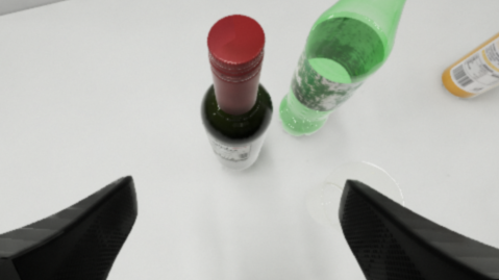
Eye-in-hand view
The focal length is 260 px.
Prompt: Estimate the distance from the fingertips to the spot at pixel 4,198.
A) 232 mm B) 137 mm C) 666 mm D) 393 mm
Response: D

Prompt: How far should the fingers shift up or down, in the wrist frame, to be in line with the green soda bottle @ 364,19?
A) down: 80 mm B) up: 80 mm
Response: B

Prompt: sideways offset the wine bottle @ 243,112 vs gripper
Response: right: 5 mm

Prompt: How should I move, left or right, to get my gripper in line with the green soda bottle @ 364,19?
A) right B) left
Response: A

